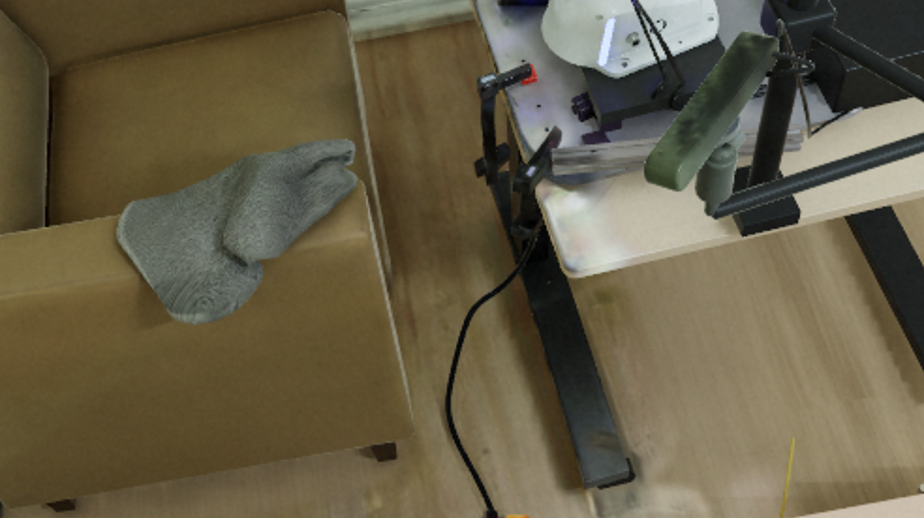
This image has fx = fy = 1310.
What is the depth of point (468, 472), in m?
2.275
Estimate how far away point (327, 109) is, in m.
2.104
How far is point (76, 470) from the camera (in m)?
2.106
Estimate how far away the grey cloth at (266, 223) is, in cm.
169.0
